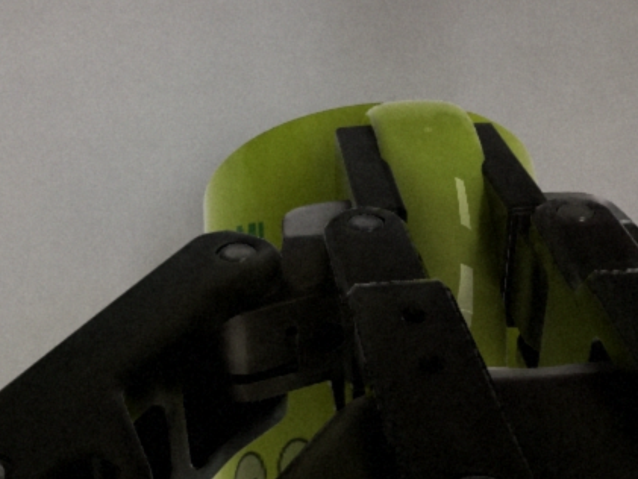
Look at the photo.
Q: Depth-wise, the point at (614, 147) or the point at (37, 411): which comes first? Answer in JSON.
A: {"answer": "point at (37, 411)"}
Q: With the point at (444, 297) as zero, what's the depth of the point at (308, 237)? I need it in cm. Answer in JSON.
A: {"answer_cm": 3.4}
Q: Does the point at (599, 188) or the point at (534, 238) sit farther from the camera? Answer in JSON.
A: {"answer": "point at (599, 188)"}
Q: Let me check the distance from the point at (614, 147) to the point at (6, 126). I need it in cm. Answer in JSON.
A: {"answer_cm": 20.1}
